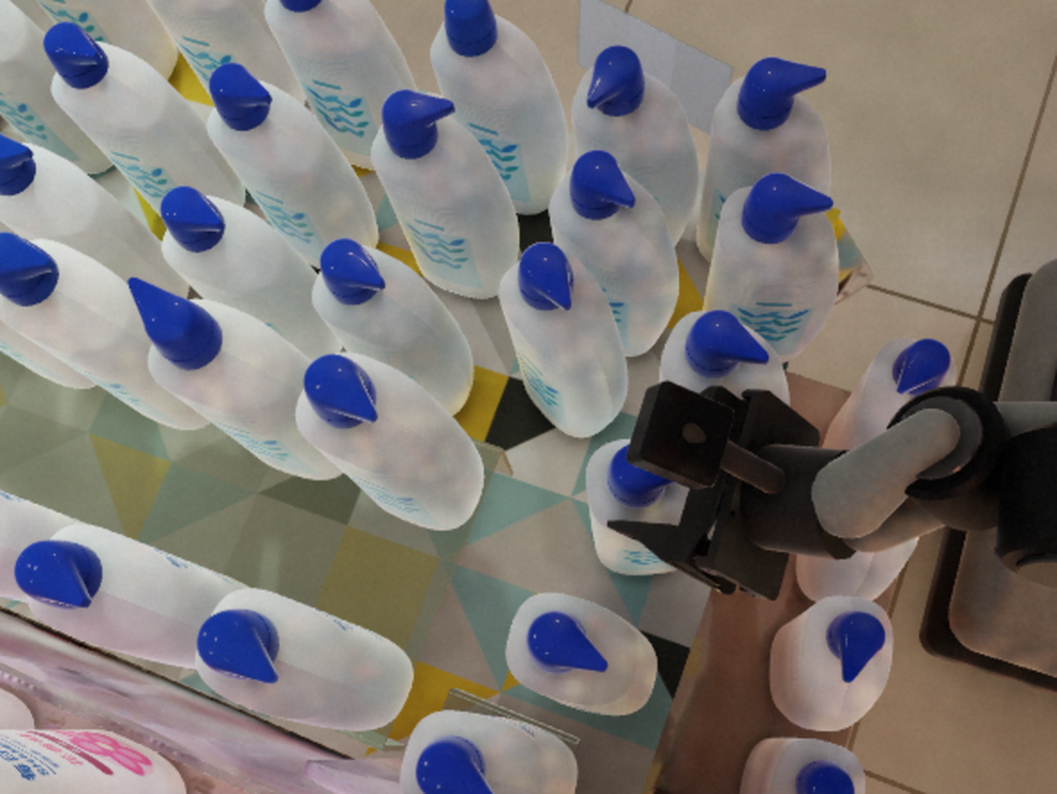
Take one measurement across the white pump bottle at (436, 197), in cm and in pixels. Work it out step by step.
Real size ≈ 8.7 cm
Edge pixels: (396, 215), (497, 170)
Size in pixels = sqrt((497 - 396)^2 + (215 - 170)^2) = 111 px
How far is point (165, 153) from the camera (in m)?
0.838
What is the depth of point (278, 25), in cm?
79.3
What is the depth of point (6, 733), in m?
0.516
